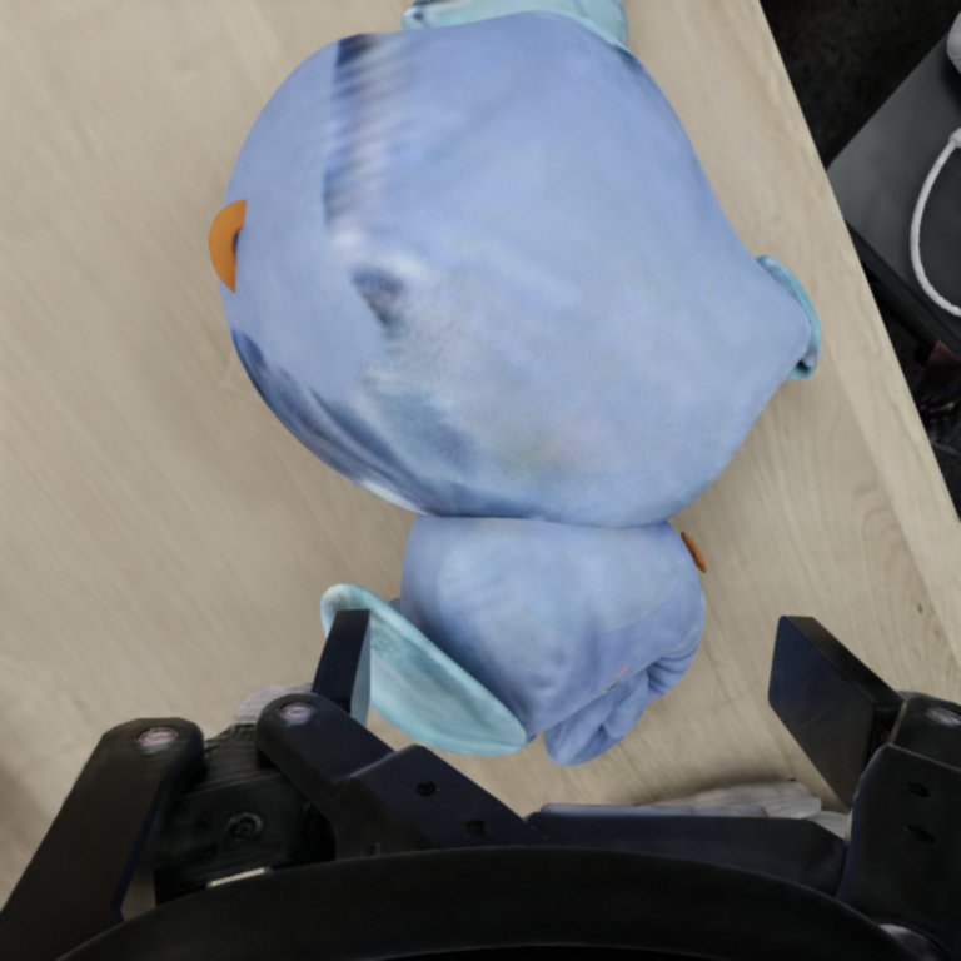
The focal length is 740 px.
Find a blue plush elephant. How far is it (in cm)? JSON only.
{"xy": [379, 264], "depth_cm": 15.4}
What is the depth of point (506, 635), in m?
0.192
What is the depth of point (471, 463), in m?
0.182
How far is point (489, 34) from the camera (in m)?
0.169
